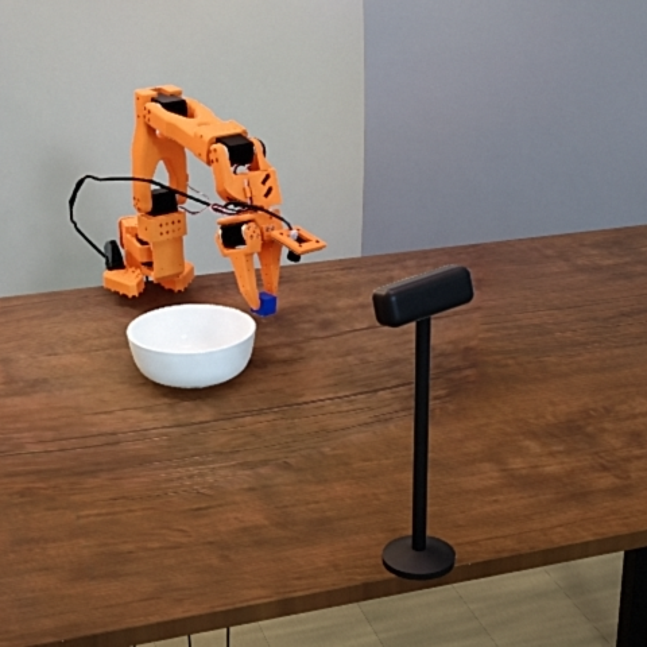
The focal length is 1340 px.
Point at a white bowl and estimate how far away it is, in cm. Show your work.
Location: (185, 349)
Endpoints: (129, 346), (253, 346)
Size in pixels = 253 - 129 = 124 px
Actual size ≈ 12.8 cm
Distance = focal length · actual size / size in pixels = 1340 · 12.8 / 124 = 138.3 cm
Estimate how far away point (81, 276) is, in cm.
223.3
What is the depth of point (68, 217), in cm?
219.0
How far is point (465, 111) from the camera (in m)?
2.352
